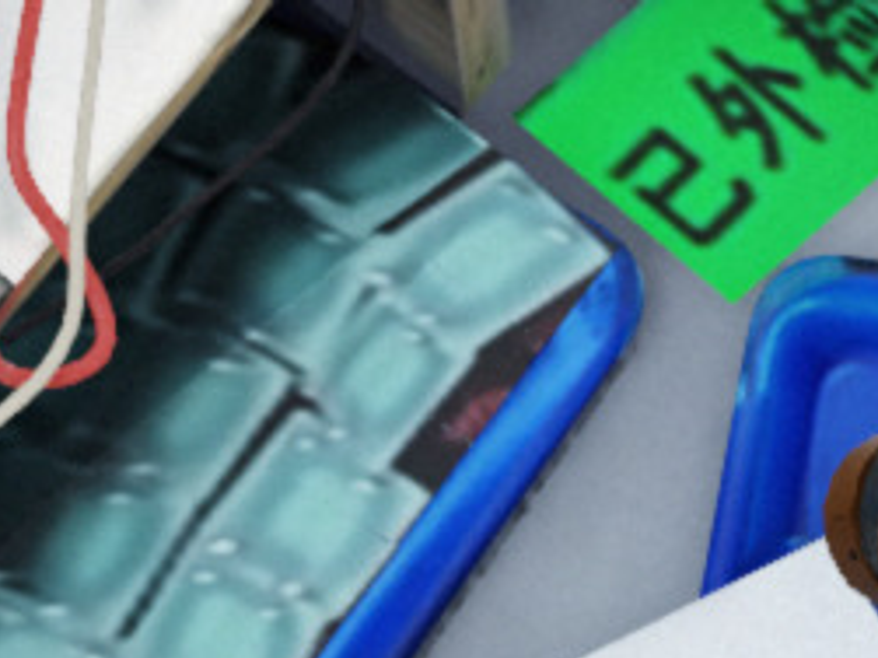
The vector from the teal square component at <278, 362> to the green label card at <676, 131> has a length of 0.14 m.
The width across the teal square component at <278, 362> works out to 0.04 m.
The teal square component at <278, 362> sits 2.43 m from the camera.
